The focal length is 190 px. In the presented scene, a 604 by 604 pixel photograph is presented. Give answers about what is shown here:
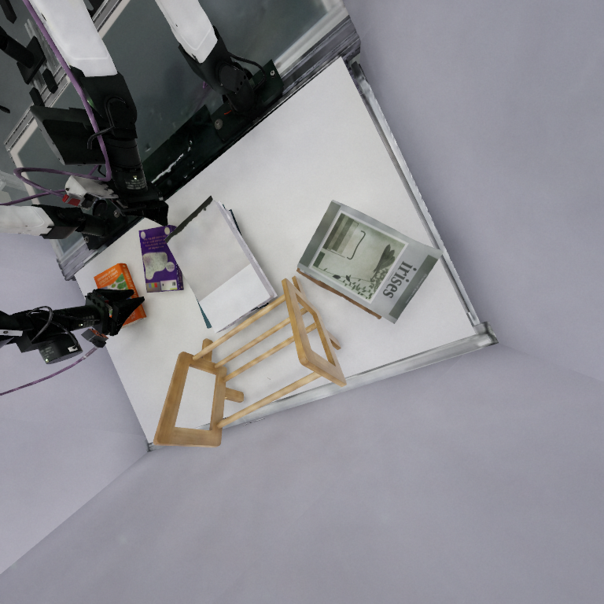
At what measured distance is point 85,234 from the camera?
2.197 ft

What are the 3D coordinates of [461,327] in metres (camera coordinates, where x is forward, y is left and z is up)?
(0.429, -0.357, -0.057)

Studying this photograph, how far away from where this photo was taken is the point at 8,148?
0.760 meters

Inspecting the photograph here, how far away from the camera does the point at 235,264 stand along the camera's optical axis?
0.431 metres

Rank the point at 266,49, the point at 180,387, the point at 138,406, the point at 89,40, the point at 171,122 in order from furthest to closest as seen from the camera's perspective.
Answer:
the point at 138,406
the point at 171,122
the point at 266,49
the point at 180,387
the point at 89,40

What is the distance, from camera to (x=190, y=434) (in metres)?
0.406

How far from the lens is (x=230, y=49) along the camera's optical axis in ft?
1.622

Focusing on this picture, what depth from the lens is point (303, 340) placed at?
0.295 metres

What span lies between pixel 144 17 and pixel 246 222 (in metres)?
0.660

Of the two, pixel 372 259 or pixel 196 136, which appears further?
pixel 196 136

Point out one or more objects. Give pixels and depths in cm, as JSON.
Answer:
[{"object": "wooden rack", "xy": [179, 434], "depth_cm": 39.0}, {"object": "grey book", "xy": [336, 255], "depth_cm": 37.2}]

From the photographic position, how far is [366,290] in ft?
1.192

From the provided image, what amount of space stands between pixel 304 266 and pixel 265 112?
1.438 ft

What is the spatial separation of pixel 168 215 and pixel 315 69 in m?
0.548

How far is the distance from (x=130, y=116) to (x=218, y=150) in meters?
0.234

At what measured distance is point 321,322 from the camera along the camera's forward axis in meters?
0.450

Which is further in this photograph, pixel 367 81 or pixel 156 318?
pixel 156 318

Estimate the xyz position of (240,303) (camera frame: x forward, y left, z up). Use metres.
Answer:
(0.437, 0.141, -0.004)
